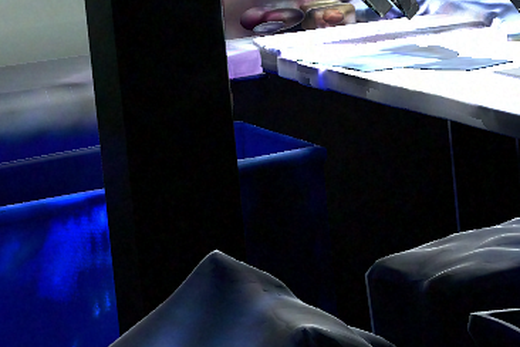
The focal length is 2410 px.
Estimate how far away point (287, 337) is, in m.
2.578
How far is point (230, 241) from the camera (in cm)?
346.1
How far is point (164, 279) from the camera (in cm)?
343.0
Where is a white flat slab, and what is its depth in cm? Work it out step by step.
Position in the image: (378, 34)
Opposite edges: (260, 48), (473, 18)
Size in pixels = sqrt((473 - 260)**2 + (48 - 18)**2) = 215 px
True size ~ 38.8 cm
Distance from the camera = focal length * true size / size in pixels = 2410 * 38.8 / 215 = 434.9 cm
